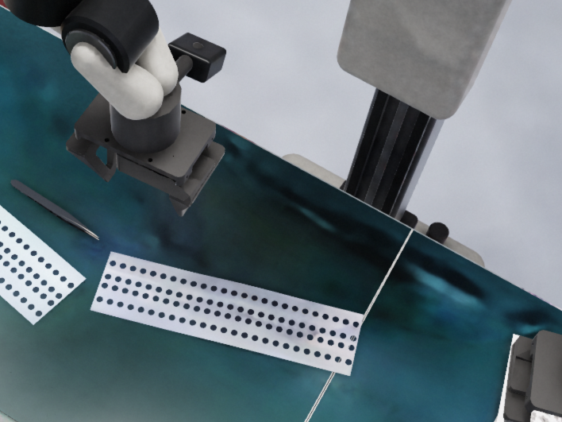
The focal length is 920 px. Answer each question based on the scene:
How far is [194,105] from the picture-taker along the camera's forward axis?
2.15 m

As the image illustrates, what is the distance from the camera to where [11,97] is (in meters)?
1.17

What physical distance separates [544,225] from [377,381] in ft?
3.89

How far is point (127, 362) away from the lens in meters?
0.99

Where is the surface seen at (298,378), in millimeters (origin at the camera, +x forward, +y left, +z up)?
(1008, -19, -184)

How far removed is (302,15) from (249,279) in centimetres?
140.4

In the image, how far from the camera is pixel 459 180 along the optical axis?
83.66 inches

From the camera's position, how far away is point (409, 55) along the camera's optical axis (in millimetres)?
1098

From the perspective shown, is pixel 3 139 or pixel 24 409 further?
pixel 3 139

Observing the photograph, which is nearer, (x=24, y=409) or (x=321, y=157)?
(x=24, y=409)

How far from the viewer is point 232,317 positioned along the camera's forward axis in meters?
1.03

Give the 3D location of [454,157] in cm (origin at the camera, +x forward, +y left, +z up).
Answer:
(216.0, -40.5, 12.4)

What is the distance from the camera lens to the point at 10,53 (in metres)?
1.20

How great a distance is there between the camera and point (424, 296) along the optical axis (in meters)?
1.08

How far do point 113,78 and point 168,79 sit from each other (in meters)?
0.05

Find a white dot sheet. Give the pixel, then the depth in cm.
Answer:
[4,268], 103.5 cm

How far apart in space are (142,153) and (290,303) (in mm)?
361

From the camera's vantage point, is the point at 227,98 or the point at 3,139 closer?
the point at 3,139
